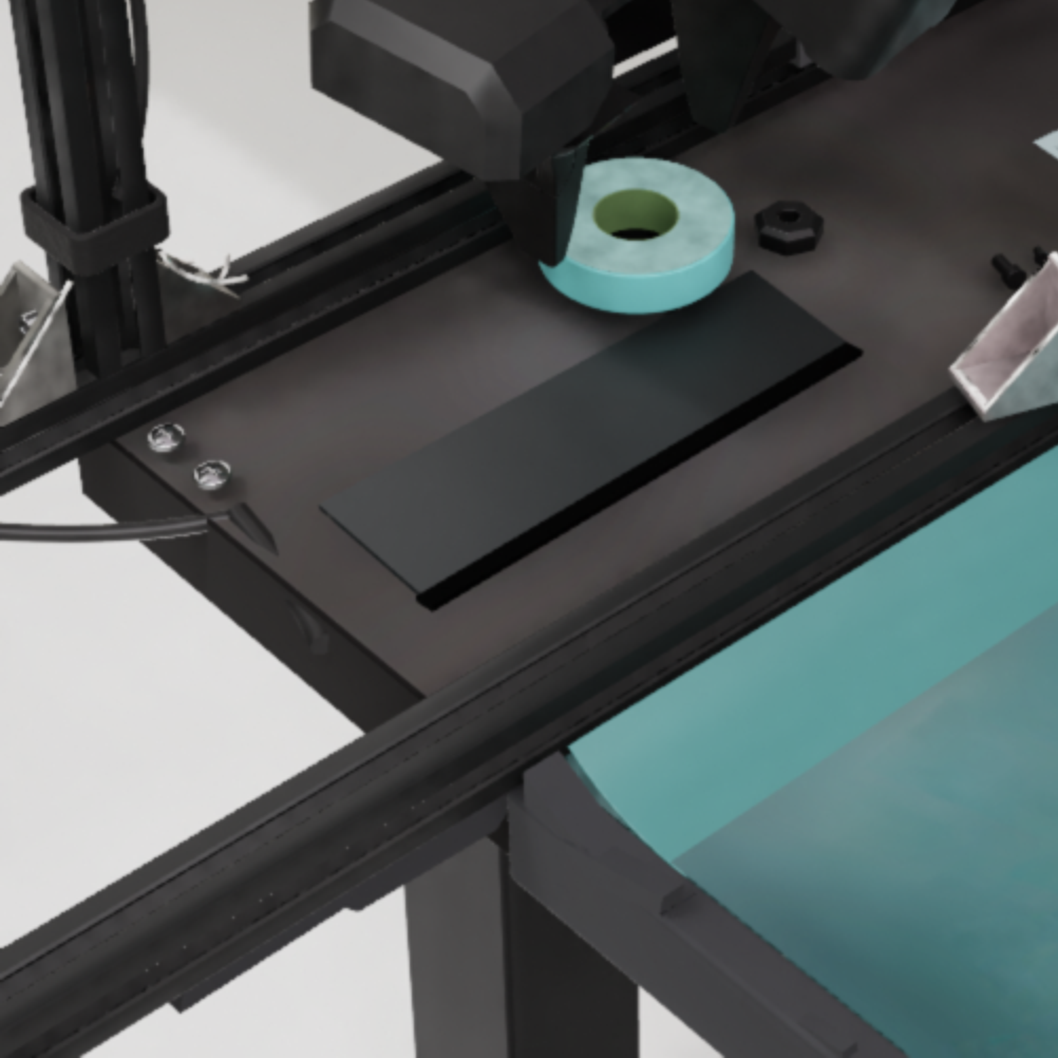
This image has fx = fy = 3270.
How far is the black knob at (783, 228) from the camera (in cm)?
85.3
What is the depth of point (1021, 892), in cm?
68.3
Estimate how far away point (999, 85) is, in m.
0.928
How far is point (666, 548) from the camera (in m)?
0.771
